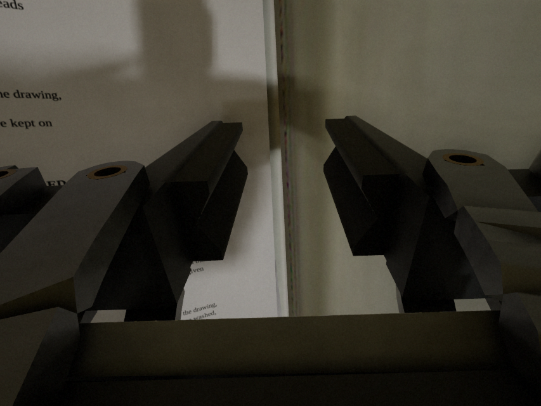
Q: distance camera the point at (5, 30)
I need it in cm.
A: Approximately 10.0 cm
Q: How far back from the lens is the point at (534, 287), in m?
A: Approximately 0.020 m
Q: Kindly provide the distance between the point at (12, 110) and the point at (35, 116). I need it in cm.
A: Approximately 0.7 cm
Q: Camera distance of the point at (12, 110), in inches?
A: Approximately 4.2 in
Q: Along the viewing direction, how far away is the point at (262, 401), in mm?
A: Approximately 18 mm
